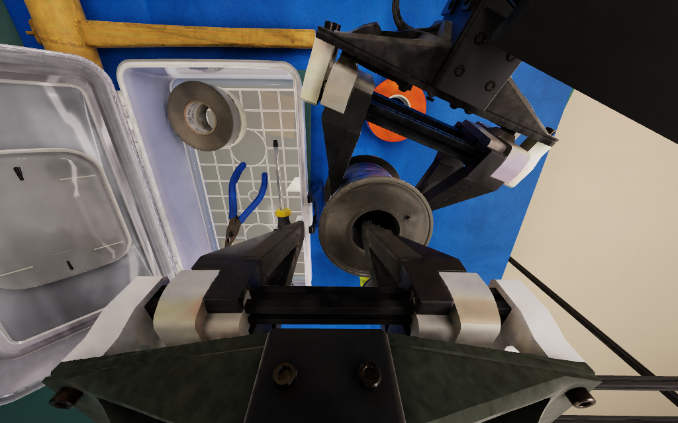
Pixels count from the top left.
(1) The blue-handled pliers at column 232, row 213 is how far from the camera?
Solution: 334 millimeters.
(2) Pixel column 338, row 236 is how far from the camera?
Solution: 160 millimeters.
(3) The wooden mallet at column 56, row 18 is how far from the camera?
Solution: 226 millimeters.
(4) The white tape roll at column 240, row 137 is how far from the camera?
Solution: 291 millimeters.
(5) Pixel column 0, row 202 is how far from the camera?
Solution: 222 millimeters.
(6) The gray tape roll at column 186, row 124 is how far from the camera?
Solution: 260 millimeters.
